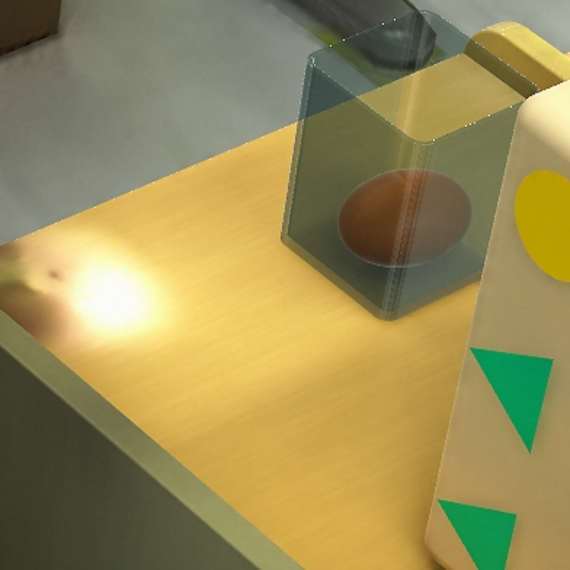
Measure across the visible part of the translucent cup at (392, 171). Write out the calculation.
Real size ≈ 10.1 cm
Edge pixels: (353, 299), (441, 17)
Size in the image = √((441 - 353)² + (299 - 17)²) = 295 px
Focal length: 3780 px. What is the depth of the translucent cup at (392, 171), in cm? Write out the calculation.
Depth = focal length × real size / size in the image = 3780 × 10.1 / 295 = 129.4 cm
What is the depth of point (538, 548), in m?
1.146
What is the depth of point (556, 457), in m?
1.125
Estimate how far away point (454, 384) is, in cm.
126.3
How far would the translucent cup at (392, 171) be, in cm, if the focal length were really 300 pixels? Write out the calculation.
Depth = focal length × real size / size in the image = 300 × 10.1 / 295 = 10.3 cm
